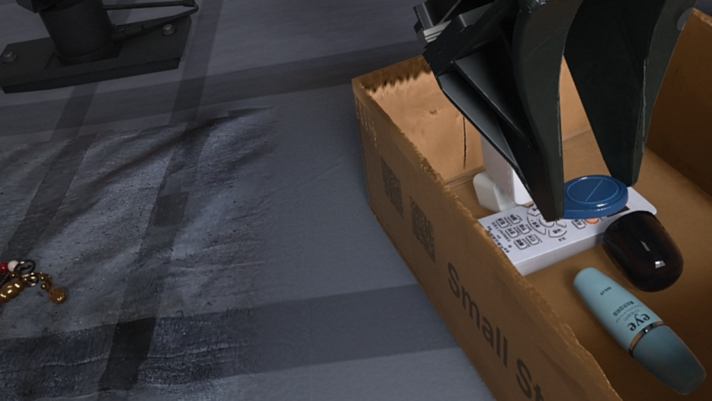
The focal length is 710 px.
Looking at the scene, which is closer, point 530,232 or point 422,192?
point 422,192

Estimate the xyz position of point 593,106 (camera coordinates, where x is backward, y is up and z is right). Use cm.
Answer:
(-30.4, 4.0, 10.1)

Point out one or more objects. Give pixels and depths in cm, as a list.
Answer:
- light blue cosmetic bottle (600, 289): 41.1 cm

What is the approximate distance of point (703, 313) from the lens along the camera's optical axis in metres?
0.414

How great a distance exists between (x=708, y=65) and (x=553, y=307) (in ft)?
0.609

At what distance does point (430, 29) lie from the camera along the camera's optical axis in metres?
0.287

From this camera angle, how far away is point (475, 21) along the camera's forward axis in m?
0.253

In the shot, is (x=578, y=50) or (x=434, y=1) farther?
(x=578, y=50)

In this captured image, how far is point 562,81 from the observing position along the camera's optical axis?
1.725 feet

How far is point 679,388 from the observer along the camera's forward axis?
366mm

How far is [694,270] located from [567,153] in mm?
137

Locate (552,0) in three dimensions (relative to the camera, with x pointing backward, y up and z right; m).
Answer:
(-0.204, 0.057, 0.056)

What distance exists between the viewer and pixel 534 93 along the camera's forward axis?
0.247 meters

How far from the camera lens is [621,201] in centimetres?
29.3

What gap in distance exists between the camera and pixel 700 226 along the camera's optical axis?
464 millimetres

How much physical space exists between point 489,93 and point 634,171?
0.235 ft

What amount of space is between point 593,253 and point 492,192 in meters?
0.076

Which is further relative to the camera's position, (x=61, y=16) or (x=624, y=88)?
(x=61, y=16)
